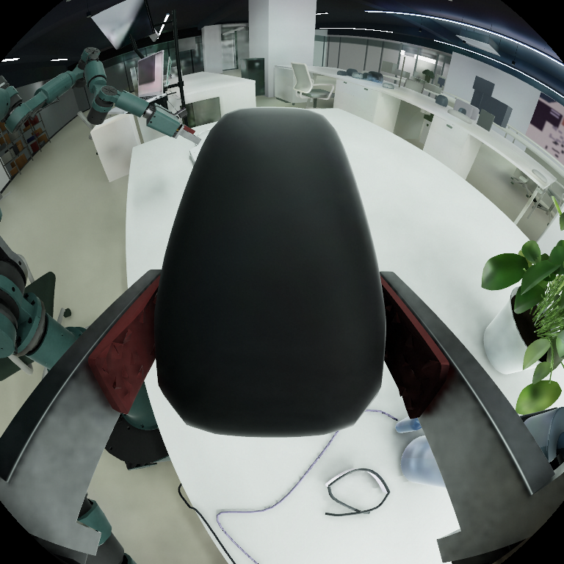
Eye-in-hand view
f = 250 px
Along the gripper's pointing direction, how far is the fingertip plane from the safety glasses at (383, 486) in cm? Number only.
1.8
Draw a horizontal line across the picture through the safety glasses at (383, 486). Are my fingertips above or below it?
Above.
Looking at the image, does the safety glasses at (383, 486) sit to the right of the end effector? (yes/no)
Yes.
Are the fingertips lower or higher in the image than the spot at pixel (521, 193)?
Lower.
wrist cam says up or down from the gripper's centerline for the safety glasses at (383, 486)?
down
